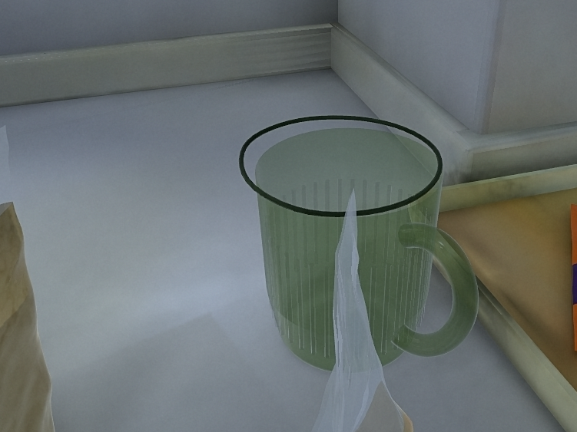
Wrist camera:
Q: Please identify which of pixel <202, 324> and the green clear cup near <391, 245> is nearest the camera.
A: The green clear cup near <391, 245> is closest.
Q: Please identify which of pixel <38, 8> and pixel <525, 398> is nearest the camera.
A: Pixel <525, 398> is closest.
Q: Please identify which of pixel <472, 134> and pixel <103, 423> is nearest the camera.
A: Pixel <103, 423> is closest.
Q: Please identify which of pixel <145, 202> and pixel <469, 354> is nearest the camera.
A: Pixel <469, 354> is closest.
Q: What distance is there between the green clear cup near <391, 245> and pixel <469, 354>?
A: roughly 89 mm
Q: How long would a straight line from pixel <472, 134> to pixel <38, 8> be?
A: That's roughly 405 mm.
